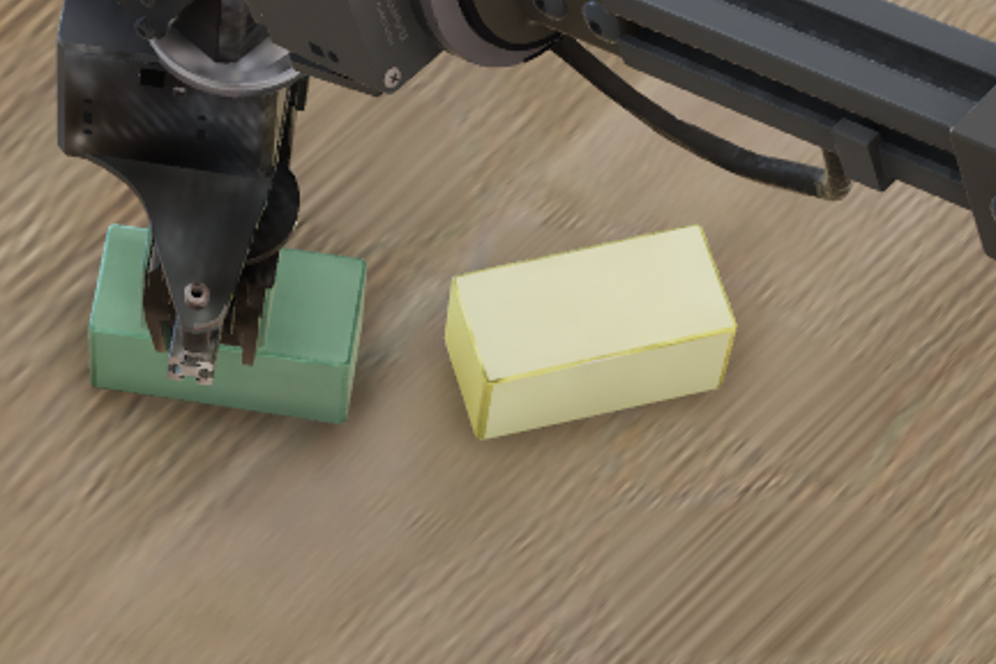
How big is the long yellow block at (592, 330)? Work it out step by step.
Physical span ≈ 6.5 cm
Endpoints: (452, 361), (728, 301)
Apparent span = sqrt((728 - 452)^2 + (361 - 301)^2) = 282 px
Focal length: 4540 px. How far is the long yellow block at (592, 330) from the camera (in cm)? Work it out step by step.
Distance = focal length * physical span / apparent span = 4540 * 6.5 / 282 = 104.6 cm
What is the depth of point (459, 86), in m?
1.103
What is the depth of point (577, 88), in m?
1.103
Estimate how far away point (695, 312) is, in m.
1.038
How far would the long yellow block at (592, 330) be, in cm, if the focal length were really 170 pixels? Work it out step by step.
Distance = focal length * physical span / apparent span = 170 * 6.5 / 282 = 3.9 cm
